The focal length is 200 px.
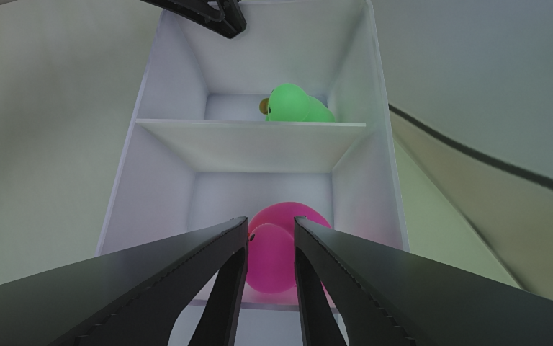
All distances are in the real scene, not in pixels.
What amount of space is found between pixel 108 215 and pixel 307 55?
0.470ft

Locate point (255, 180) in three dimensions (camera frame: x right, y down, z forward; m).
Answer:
(-0.016, 0.006, 0.154)

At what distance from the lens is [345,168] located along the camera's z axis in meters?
0.127

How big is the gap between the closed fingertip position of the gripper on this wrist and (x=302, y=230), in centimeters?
2.9

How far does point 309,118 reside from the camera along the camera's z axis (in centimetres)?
13.8

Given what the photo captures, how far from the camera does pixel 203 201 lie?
0.490 ft

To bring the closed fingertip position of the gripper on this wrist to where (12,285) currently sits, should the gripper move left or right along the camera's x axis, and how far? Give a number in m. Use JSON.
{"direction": "left", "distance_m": 0.026}

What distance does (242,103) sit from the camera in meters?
0.176

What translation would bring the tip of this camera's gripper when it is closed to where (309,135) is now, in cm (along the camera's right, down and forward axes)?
(1.9, -4.3, 1.3)

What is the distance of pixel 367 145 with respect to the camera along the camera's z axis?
9.7 cm

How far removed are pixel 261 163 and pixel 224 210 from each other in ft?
0.150

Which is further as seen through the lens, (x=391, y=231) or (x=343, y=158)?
(x=343, y=158)

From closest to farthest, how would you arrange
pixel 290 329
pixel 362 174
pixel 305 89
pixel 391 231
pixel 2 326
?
1. pixel 2 326
2. pixel 391 231
3. pixel 362 174
4. pixel 290 329
5. pixel 305 89

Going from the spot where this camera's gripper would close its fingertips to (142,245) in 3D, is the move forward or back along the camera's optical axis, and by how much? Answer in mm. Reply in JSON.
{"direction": "back", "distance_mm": 49}

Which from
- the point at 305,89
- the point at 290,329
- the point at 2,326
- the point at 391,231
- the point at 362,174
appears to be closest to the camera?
the point at 2,326

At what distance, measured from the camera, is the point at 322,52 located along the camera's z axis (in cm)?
13.5

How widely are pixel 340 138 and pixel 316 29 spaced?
0.237 ft

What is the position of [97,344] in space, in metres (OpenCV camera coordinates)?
(-0.014, 0.014, 0.016)

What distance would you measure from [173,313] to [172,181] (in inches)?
4.22

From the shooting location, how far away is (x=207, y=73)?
15.7cm

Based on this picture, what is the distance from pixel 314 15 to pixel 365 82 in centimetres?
5.0

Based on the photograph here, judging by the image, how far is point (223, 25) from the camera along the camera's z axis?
4.60 inches

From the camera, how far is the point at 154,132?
0.322 ft

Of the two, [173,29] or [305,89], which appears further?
[305,89]

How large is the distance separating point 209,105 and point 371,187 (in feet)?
0.487

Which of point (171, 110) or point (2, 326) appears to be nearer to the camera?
point (2, 326)

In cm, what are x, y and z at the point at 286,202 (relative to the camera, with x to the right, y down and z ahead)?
(0.6, 1.6, 10.9)
